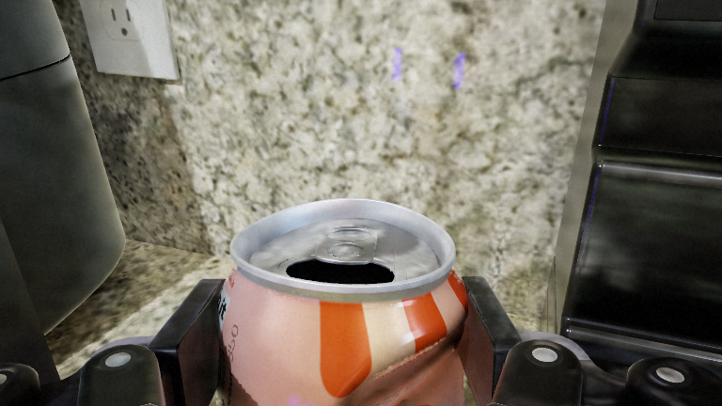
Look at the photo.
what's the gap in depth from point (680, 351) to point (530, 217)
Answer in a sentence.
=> The difference in camera distance, point (530, 217) minus point (680, 351), is 98 millimeters.
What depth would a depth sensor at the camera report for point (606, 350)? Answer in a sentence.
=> Looking through the camera, point (606, 350) is about 226 millimeters away.
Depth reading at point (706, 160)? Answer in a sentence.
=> The depth of point (706, 160) is 205 millimeters.
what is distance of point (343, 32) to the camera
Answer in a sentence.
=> The camera is separated from point (343, 32) by 303 millimeters.
